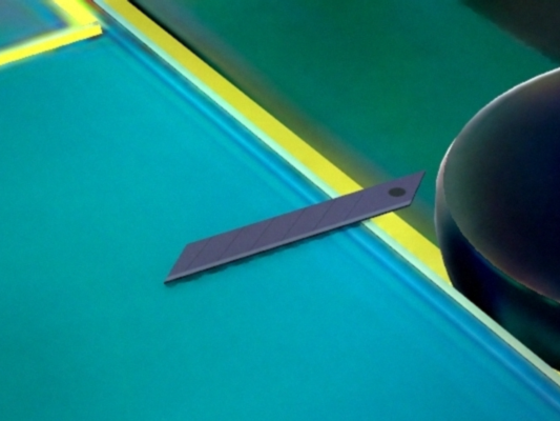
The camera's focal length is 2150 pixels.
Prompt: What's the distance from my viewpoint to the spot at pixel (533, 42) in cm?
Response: 212.3cm

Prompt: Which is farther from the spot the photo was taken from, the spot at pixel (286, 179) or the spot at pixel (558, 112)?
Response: the spot at pixel (558, 112)

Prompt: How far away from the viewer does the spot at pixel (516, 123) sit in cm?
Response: 112.9cm

